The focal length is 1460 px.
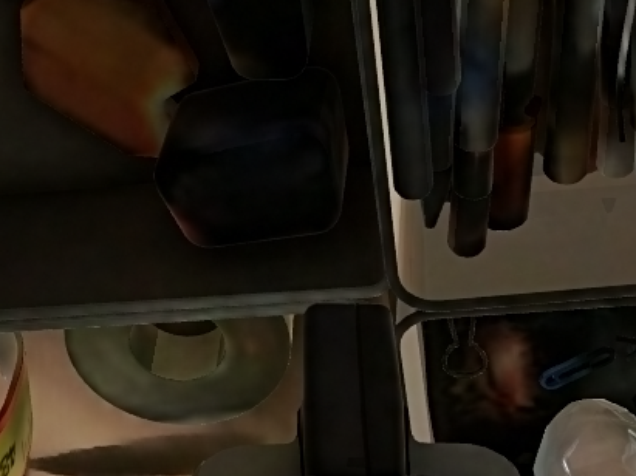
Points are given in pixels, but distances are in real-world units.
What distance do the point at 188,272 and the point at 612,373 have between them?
0.395ft

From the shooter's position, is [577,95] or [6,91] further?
[6,91]

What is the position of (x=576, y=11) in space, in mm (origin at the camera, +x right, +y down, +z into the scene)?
(53, -46, 301)

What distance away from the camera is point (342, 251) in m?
0.342

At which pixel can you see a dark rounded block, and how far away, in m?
[235, 133], 0.327 m

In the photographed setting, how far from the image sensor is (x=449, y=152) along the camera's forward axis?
1.032 feet

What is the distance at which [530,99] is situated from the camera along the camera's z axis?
315 millimetres

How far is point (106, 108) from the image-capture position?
34.8 cm

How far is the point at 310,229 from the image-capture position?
336 mm

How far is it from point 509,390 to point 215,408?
8.0cm

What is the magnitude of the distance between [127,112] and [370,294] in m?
0.074

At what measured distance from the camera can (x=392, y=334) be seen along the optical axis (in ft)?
0.586

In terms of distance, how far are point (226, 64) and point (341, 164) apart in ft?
0.122

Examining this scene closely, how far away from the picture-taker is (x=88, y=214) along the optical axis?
0.364m

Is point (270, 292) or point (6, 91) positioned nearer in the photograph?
point (270, 292)

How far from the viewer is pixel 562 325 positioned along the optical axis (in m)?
0.384

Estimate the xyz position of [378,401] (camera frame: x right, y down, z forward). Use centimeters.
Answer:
(0.7, 1.9, 16.5)
